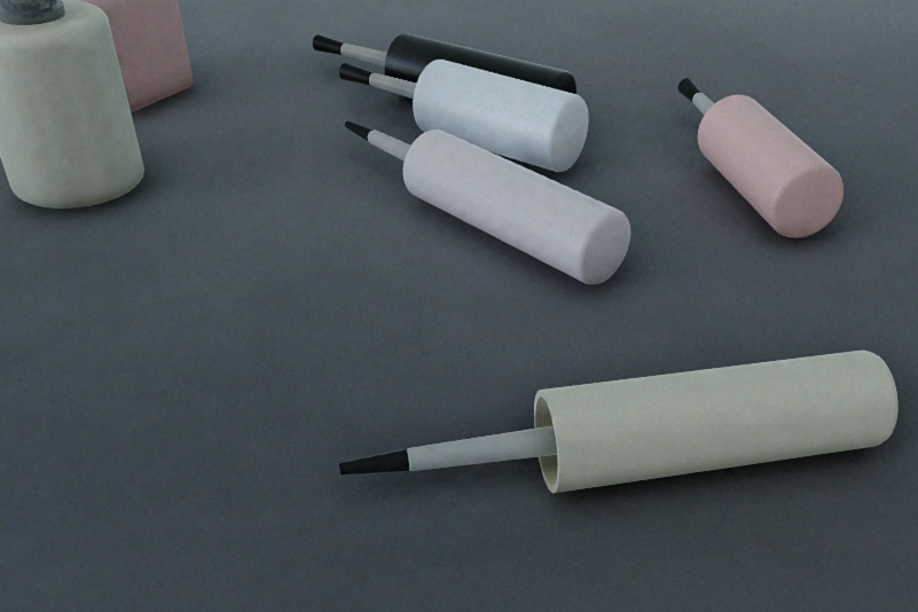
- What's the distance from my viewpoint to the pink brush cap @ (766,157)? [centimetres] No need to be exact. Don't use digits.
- Twenty-one centimetres.
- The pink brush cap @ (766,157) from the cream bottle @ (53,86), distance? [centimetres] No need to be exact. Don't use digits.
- Fifteen centimetres.
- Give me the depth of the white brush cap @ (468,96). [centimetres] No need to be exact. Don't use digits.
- Twenty-three centimetres.
